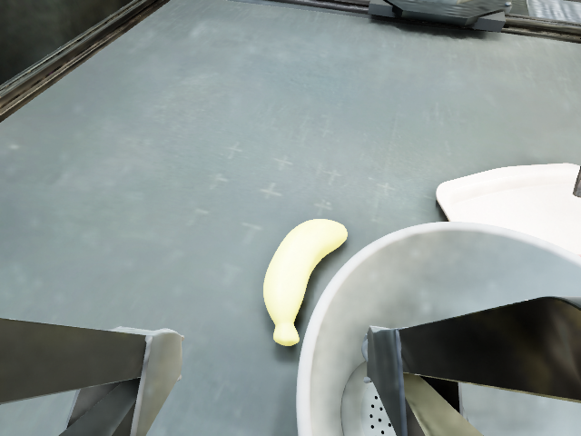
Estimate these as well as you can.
At what distance from the camera does pixel [376, 225] appear? (in mm) Just the number. -> 254
In terms of distance from the camera, by what margin does pixel [219, 202] exceed pixel [183, 330]? (in mm) Just the number. -> 63
How far off is the yellow banana at [290, 263] from whoever took this picture? (in mm) Just the number. -> 197
Guess how far pixel [136, 206] is from the lens. (in mm) Just the number. -> 264
